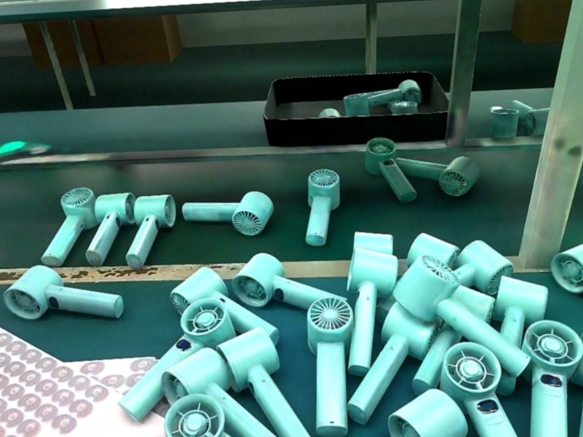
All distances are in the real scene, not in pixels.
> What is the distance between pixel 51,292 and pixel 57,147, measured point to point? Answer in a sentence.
Measured in 3D, the distance from pixel 51,292 to pixel 57,147 is 60.5 cm.
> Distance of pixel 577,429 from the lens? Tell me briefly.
Along the camera's viewing axis, pixel 577,429 is 49.2 cm out.
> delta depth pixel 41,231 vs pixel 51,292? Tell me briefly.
The extra depth of pixel 41,231 over pixel 51,292 is 20.0 cm.
